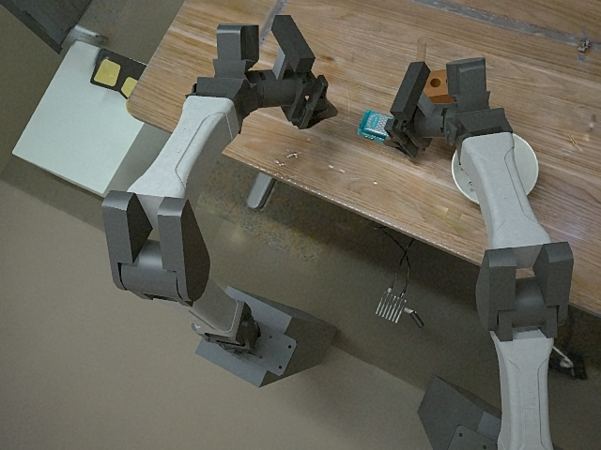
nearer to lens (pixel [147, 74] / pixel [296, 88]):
pixel [296, 88]
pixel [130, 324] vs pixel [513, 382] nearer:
pixel [513, 382]
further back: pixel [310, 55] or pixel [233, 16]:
pixel [233, 16]
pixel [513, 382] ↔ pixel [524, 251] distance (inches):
7
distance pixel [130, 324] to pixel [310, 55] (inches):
60
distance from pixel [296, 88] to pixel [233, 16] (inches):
17
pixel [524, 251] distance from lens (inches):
21
